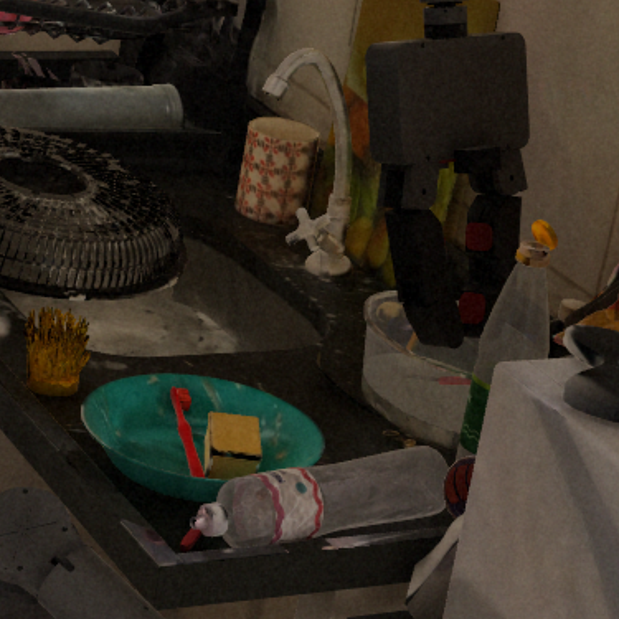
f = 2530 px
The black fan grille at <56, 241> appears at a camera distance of 9 ft.
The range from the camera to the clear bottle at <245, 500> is 7 ft.
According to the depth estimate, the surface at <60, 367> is 8 ft from the camera.
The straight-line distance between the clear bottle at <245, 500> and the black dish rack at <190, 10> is 3 ft.
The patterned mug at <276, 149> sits 9 ft from the camera.
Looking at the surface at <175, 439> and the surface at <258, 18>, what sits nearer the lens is the surface at <175, 439>.
